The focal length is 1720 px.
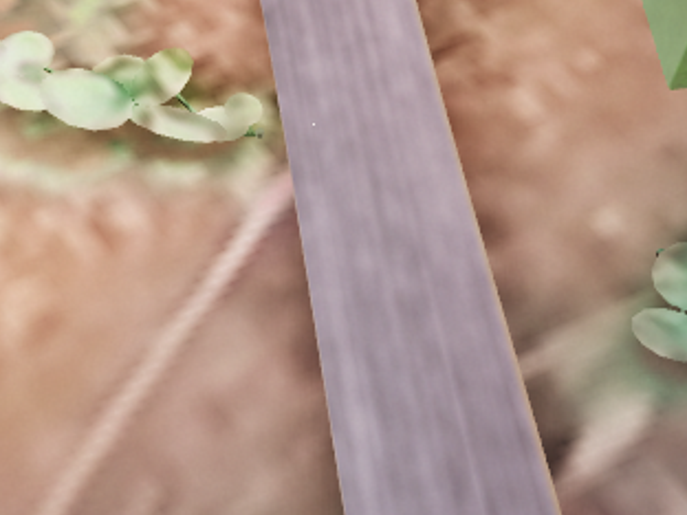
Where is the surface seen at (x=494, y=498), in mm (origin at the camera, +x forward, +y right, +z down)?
(216, 19, 30)

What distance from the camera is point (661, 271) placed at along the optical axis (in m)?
0.250

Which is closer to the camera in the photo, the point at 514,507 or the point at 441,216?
the point at 514,507

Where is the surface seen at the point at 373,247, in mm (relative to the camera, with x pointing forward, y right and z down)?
(246, 4, -1)

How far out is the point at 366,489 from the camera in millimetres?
217

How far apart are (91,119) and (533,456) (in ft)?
0.302

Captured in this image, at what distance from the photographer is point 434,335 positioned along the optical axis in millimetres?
234

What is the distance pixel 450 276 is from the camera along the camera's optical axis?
0.795ft

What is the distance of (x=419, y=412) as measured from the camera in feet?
0.738

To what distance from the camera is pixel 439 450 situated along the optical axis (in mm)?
221

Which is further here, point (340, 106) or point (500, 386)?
point (340, 106)

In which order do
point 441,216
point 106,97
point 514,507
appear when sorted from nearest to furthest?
point 514,507 < point 441,216 < point 106,97

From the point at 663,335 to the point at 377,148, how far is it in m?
0.052

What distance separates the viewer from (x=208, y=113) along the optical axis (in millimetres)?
274

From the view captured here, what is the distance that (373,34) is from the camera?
0.916ft

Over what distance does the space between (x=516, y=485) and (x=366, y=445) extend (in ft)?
0.065

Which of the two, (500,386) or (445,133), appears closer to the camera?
(500,386)

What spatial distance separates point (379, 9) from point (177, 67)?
3.5 centimetres

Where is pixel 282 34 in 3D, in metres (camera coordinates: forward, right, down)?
(0.281, -0.010, -0.036)

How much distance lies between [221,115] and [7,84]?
3.4cm

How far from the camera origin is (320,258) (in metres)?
0.246

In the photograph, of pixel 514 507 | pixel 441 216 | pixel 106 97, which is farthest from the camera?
pixel 106 97
